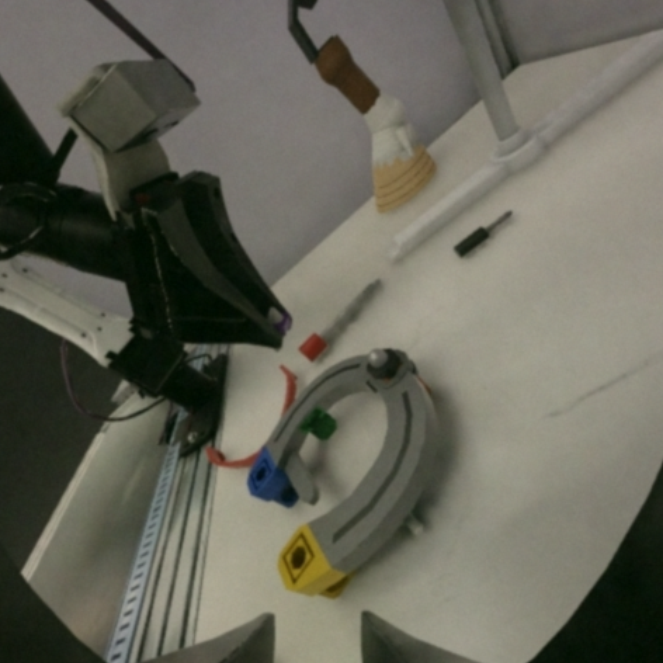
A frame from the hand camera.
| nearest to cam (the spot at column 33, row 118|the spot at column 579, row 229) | the spot at column 579, row 229 |
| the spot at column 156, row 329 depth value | 22.5 cm |
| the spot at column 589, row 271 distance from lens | 24.4 cm |
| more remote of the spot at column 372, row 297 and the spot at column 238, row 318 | the spot at column 372, row 297 |
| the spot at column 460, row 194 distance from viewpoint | 39.5 cm |
